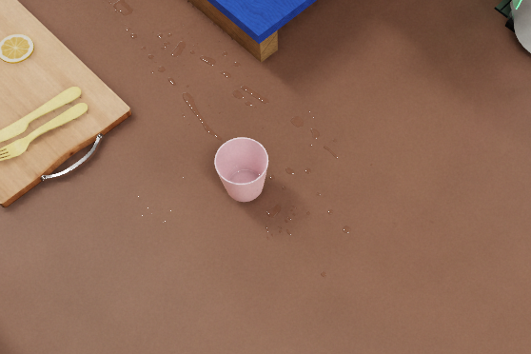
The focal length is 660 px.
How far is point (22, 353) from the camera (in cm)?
89.7
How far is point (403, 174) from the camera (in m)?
1.061
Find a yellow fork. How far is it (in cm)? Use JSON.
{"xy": [75, 113], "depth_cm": 104.6}
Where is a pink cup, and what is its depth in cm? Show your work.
Position in the image: (236, 163)
Endpoints: (241, 137), (241, 201)
Size in pixels = 201 - 137 = 64 px
Physical size: about 10.1 cm
Depth = focal length * physical size / size in pixels = 660 * 10.1 / 64 = 104.2 cm
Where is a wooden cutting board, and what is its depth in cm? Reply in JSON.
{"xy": [5, 98], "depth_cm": 105.7}
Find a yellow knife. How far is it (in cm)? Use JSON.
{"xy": [20, 127], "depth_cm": 103.0}
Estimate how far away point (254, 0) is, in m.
1.066
